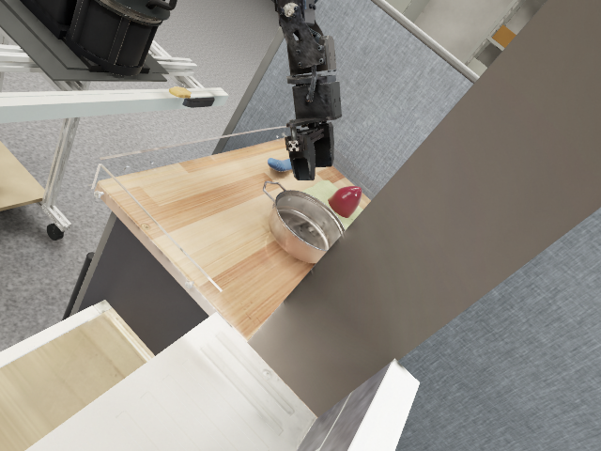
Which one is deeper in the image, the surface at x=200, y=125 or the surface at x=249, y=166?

surface at x=200, y=125

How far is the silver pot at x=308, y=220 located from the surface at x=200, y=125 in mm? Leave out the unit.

1376

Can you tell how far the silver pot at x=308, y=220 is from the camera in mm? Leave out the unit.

517

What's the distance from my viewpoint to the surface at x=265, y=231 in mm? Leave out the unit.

456

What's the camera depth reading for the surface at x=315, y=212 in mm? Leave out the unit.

514

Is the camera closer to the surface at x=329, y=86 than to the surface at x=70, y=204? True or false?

True

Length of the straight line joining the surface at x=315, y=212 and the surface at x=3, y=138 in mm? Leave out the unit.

1065

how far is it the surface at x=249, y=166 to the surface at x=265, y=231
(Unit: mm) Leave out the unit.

118

